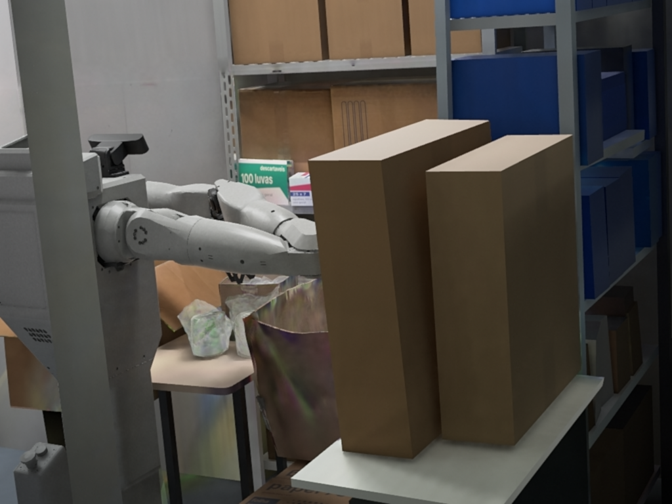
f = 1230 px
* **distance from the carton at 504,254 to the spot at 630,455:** 1.44 m.
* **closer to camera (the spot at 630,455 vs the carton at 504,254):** The carton at 504,254.
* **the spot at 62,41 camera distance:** 2.47 m.
